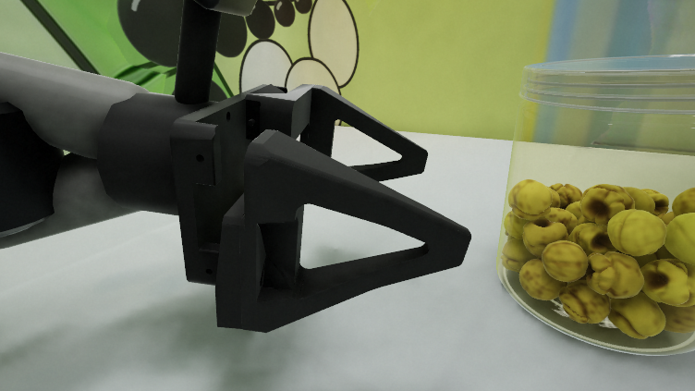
the clear plastic container at [655, 87] depth (from camera): 4.0 inches
the spot at [394, 257] distance from the clear plastic container at [655, 87]: 4.0 inches
range to the spot at [421, 324]: 6.6 inches
depth order the spot at [374, 166] vs the spot at [77, 100] - farther: the spot at [374, 166]
lens-to-spot at [367, 309] distance: 7.1 inches
